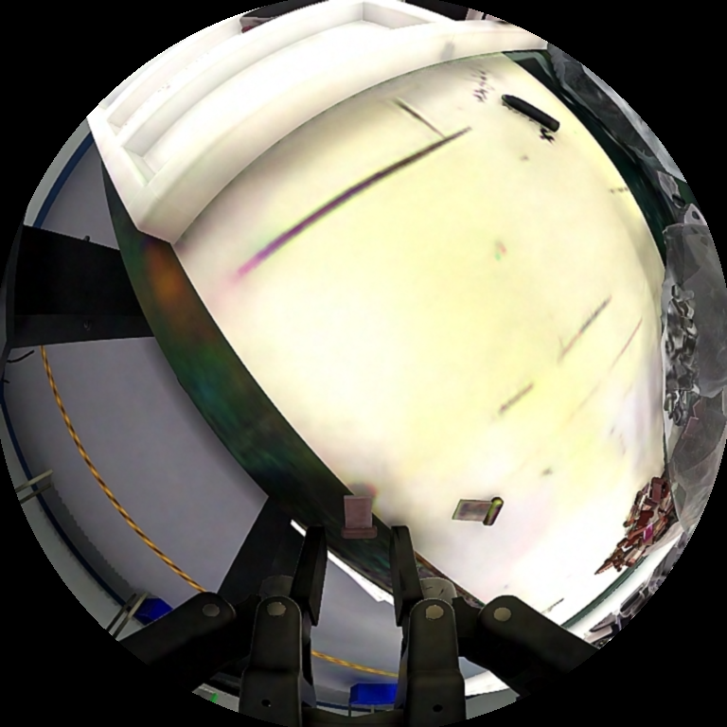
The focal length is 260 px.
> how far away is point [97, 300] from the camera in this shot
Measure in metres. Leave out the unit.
0.235
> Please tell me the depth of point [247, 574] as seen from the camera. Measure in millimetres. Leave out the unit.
445
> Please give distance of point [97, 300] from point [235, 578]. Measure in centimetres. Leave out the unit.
67.8
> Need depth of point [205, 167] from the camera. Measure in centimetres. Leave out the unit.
5.6
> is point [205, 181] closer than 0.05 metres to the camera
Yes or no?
No
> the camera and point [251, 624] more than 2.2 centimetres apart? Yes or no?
Yes
